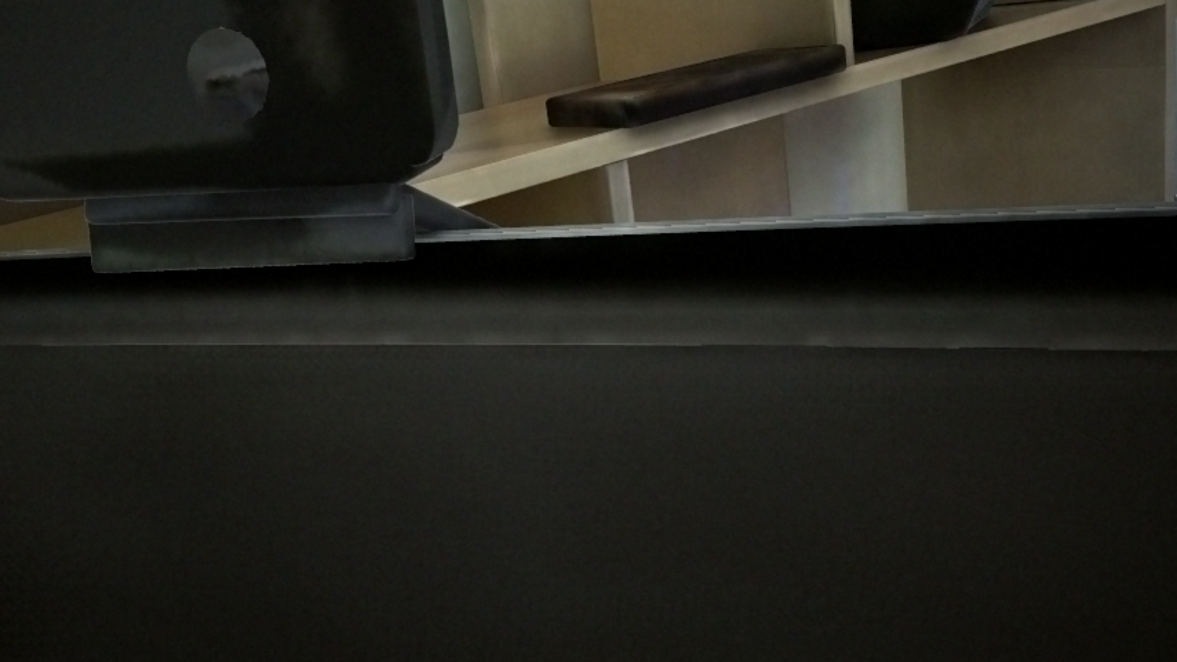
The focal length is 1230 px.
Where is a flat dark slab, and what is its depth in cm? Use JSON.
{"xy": [587, 104], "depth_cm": 68.4}
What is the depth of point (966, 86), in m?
1.135
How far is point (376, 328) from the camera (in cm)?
19.2
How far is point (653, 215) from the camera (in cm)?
100.2
